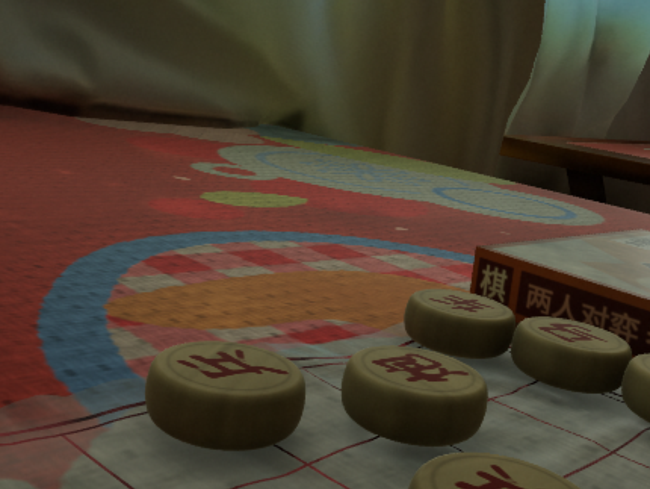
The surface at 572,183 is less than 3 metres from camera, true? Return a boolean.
True
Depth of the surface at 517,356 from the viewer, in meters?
0.202
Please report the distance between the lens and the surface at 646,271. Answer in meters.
0.265
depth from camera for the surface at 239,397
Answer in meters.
0.138
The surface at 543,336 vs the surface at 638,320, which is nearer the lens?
surface at 543,336
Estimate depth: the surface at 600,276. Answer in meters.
0.248
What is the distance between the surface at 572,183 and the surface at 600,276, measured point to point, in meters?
0.935
